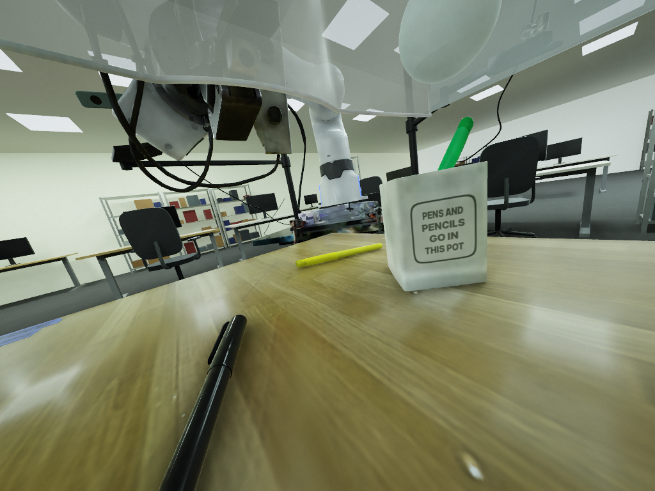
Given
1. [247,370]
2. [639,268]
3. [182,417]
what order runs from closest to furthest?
1. [182,417]
2. [247,370]
3. [639,268]

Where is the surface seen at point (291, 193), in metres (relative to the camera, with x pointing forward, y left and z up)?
(0.918, 0.172, 0.248)

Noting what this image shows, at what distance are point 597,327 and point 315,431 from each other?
5.94 inches

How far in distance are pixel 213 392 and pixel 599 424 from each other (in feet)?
0.485

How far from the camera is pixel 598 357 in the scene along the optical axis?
8.6 centimetres

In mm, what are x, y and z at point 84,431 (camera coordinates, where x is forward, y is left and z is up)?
(96, 120, -92)

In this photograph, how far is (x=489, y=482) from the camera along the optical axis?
0.057 meters

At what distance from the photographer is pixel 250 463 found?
0.235 feet

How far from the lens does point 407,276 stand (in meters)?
0.164

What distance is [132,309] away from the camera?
0.808ft

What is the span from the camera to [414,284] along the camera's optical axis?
16.5 centimetres

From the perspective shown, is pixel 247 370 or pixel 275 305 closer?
pixel 247 370

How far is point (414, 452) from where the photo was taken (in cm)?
6.7

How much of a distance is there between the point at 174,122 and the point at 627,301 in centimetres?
39.7

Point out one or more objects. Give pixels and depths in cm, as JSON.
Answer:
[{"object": "black pen", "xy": [186, 465], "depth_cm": 6.5}, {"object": "white pen holder", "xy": [422, 249], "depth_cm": 15.7}]

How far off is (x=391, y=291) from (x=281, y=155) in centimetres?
88.4

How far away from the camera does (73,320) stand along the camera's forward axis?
9.60 inches

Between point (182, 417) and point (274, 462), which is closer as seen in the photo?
point (274, 462)
